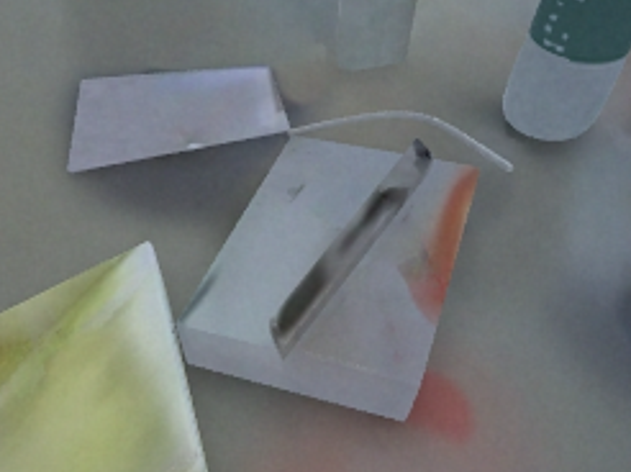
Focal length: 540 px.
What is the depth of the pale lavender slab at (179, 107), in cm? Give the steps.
True size ≈ 15.2 cm
Edges: (74, 127), (276, 89)
Size in the image = √((276 - 74)² + (127 - 89)²) = 206 px
Depth = focal length × true size / size in the image = 540 × 15.2 / 206 = 39.8 cm
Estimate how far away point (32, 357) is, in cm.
22.3
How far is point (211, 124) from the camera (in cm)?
38.6
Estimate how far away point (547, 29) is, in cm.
31.7
